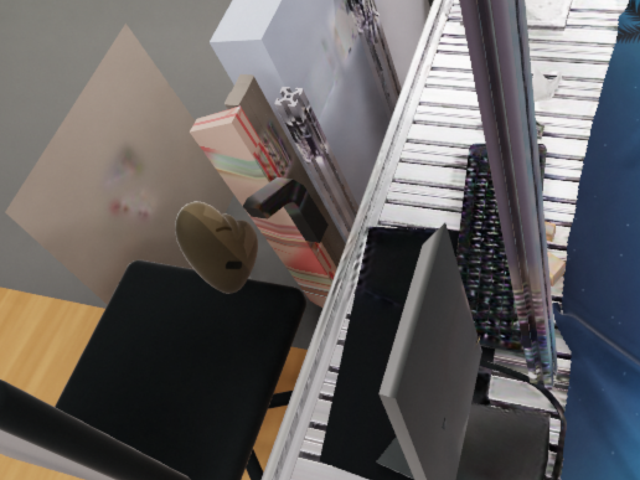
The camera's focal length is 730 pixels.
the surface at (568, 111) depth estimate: 113.0 centimeters.
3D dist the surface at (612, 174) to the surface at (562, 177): 7.4 centimeters.
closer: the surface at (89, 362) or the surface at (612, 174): The surface at (612, 174).
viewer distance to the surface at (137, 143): 182.7 centimeters.
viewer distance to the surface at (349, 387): 100.7 centimeters.
